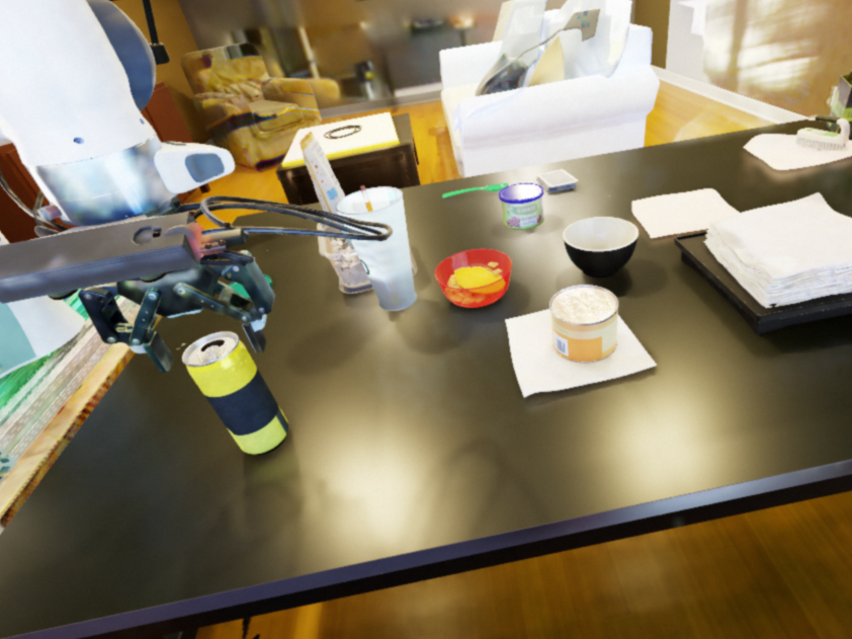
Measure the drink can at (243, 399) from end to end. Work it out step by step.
True size ~ 14.5 cm
Endpoints: (202, 337), (276, 448)
Size in the image = sqrt((276 - 202)**2 + (448 - 337)**2) = 133 px
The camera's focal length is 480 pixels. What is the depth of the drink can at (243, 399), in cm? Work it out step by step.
Distance = focal length * true size / size in the image = 480 * 14.5 / 133 = 52.3 cm
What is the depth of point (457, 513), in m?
0.459
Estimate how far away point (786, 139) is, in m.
1.133
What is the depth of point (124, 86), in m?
0.356
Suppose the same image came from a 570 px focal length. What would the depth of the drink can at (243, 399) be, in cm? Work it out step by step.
Distance = focal length * true size / size in the image = 570 * 14.5 / 133 = 62.1 cm
